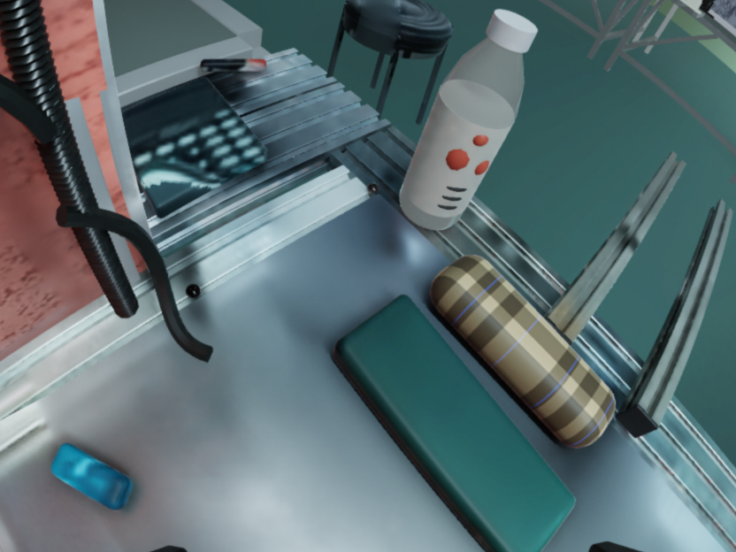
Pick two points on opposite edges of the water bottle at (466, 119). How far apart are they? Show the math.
Real size ≈ 5.8 cm
Edge pixels: (433, 105), (506, 136)
Size in the image = √((506 - 433)² + (136 - 105)²) = 79 px
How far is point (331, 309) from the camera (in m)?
0.33
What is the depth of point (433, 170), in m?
0.34
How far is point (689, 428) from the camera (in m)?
0.35
